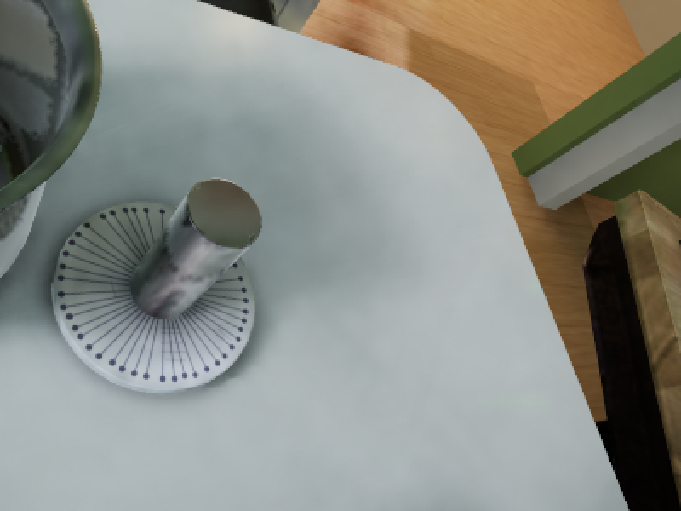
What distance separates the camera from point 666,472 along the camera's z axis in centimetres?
51.0

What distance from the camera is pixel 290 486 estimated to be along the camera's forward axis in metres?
0.268

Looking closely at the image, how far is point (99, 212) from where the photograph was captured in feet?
0.895

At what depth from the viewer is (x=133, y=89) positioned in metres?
0.320

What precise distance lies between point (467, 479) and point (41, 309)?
26.6 cm

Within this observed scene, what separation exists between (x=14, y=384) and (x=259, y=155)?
203mm

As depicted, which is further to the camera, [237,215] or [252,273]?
[252,273]

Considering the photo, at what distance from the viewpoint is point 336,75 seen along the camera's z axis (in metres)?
0.447

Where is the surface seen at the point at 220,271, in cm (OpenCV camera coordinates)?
(-5.1, 0.7, 22.1)

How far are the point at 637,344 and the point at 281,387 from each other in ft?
1.496

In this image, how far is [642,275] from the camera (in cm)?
60.2

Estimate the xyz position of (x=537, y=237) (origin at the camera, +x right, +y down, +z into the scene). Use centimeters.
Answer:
(72.5, -6.6, 201.7)

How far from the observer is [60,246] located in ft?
0.830

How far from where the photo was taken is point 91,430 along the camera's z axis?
226 mm

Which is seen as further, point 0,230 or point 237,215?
point 237,215

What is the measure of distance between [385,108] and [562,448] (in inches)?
12.07

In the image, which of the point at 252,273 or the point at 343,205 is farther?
the point at 343,205
